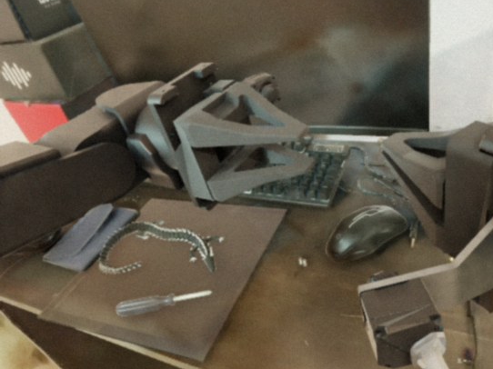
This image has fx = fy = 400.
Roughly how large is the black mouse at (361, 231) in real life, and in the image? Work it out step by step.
Actual size ≈ 12.1 cm
Edge pixels: (327, 255), (395, 209)
Size in the image = √((395 - 327)² + (255 - 209)²) = 82 px
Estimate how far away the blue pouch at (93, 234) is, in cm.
67.5
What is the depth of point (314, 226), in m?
0.610
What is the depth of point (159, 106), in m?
0.278
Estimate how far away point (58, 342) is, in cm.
86.0
